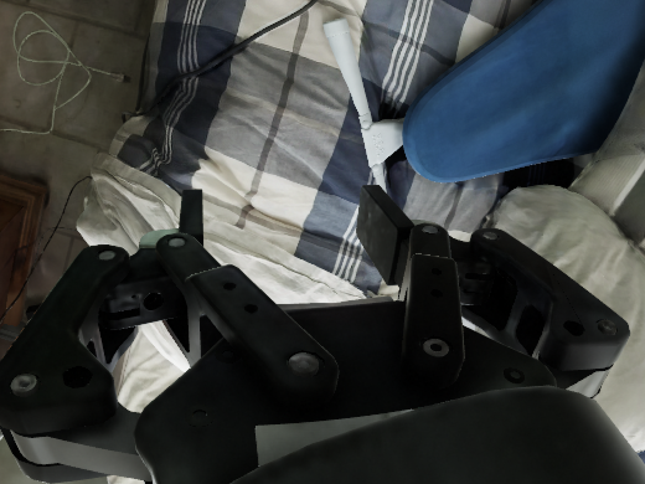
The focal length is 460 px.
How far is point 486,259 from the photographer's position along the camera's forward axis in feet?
0.43

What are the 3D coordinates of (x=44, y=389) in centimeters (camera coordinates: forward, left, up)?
(6.7, 4.6, -2.8)

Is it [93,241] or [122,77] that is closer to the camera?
[93,241]

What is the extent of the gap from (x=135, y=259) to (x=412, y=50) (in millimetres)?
541

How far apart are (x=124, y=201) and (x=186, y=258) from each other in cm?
52.4

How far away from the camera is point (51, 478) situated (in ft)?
0.24

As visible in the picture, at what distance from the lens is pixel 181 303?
12.2cm

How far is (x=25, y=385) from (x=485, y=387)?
0.08 meters

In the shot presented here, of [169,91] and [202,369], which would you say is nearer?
[202,369]

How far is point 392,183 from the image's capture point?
646mm

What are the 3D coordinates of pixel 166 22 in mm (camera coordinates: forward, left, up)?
(583, 218, 315)

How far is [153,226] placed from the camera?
22.36 inches

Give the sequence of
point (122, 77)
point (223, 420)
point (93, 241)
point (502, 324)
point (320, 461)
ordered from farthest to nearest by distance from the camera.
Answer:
point (122, 77) → point (93, 241) → point (502, 324) → point (223, 420) → point (320, 461)

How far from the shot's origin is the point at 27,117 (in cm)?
96.0

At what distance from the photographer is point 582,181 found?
0.67 metres

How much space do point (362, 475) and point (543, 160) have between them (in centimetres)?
73.4

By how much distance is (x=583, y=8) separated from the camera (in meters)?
0.60

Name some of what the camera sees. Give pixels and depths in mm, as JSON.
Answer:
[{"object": "ironing board", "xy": [560, 65], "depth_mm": 615}]
